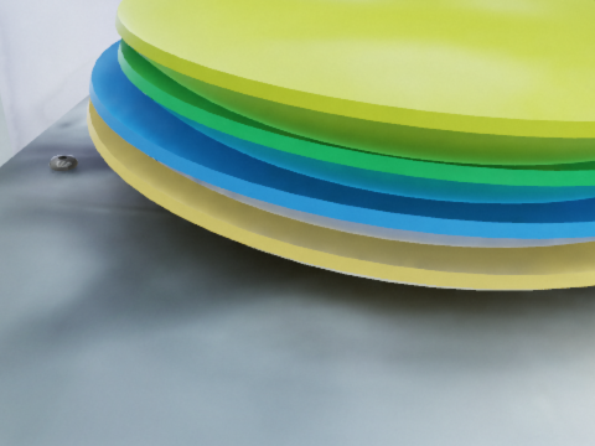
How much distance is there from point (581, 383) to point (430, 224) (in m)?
0.062

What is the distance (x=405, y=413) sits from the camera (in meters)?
0.136

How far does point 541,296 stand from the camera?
174 millimetres

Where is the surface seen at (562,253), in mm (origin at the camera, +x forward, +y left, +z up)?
(168, -73, -8)

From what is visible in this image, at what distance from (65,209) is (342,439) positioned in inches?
4.76

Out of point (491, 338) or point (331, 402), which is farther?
point (491, 338)

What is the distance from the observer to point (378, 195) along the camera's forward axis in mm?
175

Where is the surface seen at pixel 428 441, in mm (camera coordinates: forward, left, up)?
(130, -28, -46)

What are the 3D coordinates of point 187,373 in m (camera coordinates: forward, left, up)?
(0.143, 0.025, -0.035)

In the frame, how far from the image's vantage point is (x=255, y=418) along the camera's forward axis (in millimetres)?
133

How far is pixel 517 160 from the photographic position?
0.429 feet

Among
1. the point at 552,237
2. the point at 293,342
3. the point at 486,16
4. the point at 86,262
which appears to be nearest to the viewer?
the point at 552,237

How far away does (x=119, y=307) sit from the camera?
0.162 m

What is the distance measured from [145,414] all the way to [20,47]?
0.617ft

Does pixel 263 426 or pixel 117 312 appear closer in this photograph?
pixel 263 426

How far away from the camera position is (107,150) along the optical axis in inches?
6.75

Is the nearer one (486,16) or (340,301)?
(340,301)

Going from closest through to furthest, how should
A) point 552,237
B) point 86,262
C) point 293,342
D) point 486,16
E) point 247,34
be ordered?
1. point 552,237
2. point 293,342
3. point 86,262
4. point 247,34
5. point 486,16

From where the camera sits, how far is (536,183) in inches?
4.81

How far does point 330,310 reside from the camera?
16.5cm

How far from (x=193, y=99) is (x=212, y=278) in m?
0.055

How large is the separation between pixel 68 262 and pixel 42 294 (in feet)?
0.049

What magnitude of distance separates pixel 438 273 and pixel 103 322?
3.31 inches
